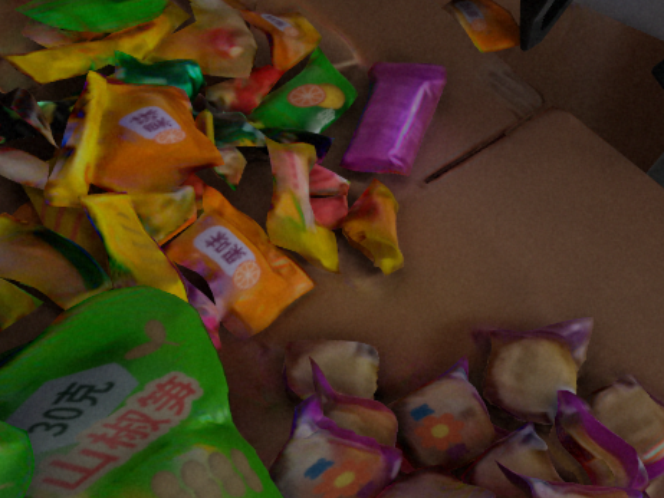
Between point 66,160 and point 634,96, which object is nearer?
point 66,160

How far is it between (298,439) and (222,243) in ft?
0.400

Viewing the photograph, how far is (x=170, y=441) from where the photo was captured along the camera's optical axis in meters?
0.465

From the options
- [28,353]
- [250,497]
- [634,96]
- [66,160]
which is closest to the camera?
[250,497]

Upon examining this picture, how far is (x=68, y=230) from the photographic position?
565 mm

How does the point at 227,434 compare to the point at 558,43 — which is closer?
the point at 227,434

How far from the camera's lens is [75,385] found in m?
0.487

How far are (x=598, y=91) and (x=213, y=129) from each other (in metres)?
0.870

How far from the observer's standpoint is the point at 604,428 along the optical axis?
49.3 cm

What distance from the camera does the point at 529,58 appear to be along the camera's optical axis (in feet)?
4.570

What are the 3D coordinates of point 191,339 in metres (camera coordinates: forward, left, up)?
(0.501, 0.061, -0.040)

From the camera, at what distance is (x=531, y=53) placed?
4.585ft

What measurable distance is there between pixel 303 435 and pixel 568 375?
0.449 ft

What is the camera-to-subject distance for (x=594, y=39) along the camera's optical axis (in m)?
1.423

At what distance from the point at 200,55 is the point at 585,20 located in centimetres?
91.7

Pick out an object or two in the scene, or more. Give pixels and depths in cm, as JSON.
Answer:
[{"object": "wrapped snack", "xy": [335, 491], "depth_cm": 47.5}, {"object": "small orange packet", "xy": [499, 32], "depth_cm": 61.0}, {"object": "purple packet", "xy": [387, 138], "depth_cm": 62.7}]

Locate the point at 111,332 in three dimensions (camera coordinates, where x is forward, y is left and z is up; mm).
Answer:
(505, 97, -37)

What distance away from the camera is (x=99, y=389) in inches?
19.00
